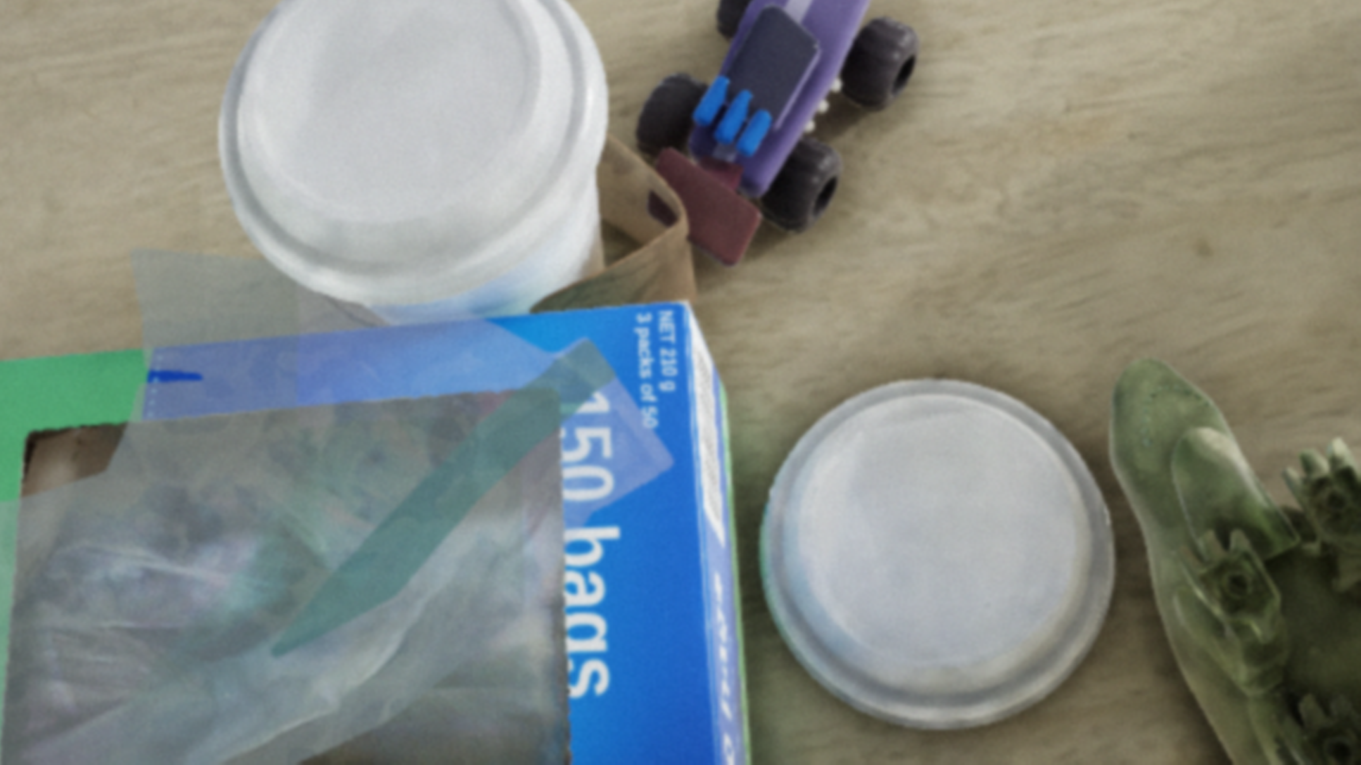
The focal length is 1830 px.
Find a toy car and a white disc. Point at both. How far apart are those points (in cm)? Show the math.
Toy car: at (744, 110), depth ≈ 49.2 cm
White disc: at (872, 568), depth ≈ 46.1 cm
Difference in the image plane ≈ 12.1 cm
Depth difference = 49.2 − 46.1 = 3.1 cm
Distance = √(difference in the image plane² + depth difference²) = √(12.1² + 3.1²) = 12.5 cm
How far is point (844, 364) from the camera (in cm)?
50.8
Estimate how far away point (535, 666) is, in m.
0.41
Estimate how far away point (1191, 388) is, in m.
0.45
